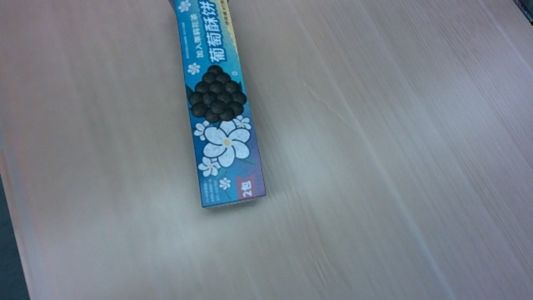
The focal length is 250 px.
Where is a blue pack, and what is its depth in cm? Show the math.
Position in the image: (230, 166)
Opposite edges: (187, 105), (246, 95)
Size in pixels = √((246 - 187)² + (105 - 95)²) = 60 px
Physical size ≈ 5.4 cm
Depth = focal length · physical size / size in pixels = 250 · 5.4 / 60 = 22.5 cm
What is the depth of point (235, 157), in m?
0.220
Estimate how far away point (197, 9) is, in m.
0.251
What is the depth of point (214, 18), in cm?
25.4
